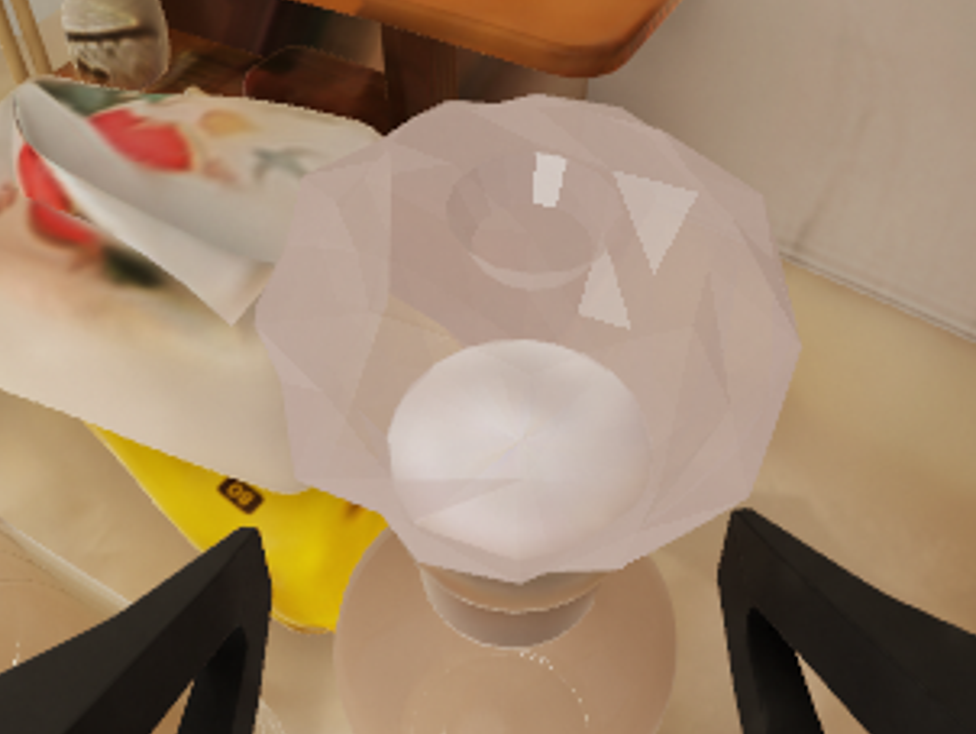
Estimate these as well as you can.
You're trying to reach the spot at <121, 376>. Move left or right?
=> Left
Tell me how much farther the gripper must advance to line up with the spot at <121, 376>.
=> Roughly 0.088 meters
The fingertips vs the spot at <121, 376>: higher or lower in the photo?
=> Lower
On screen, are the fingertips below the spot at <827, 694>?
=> No
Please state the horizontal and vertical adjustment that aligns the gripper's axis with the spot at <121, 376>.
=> Left by 0.101 meters and down by 0.023 meters
